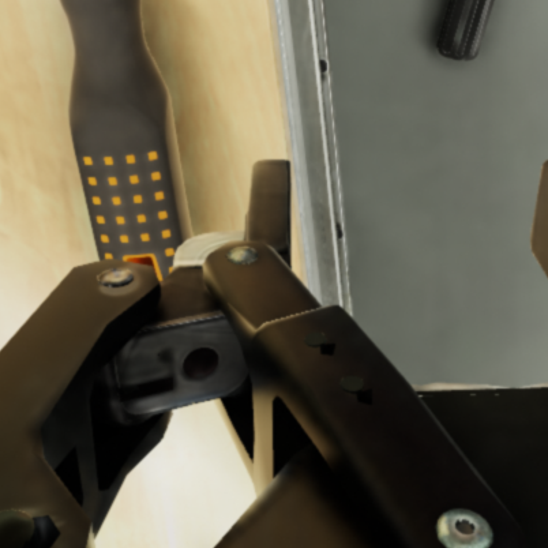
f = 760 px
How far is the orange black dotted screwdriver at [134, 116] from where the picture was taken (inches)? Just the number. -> 8.3
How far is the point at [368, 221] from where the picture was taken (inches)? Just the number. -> 19.0
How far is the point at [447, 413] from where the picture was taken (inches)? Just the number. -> 3.5
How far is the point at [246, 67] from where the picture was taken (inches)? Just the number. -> 9.0
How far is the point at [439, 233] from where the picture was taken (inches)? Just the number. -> 19.0
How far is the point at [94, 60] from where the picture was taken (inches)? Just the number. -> 8.1
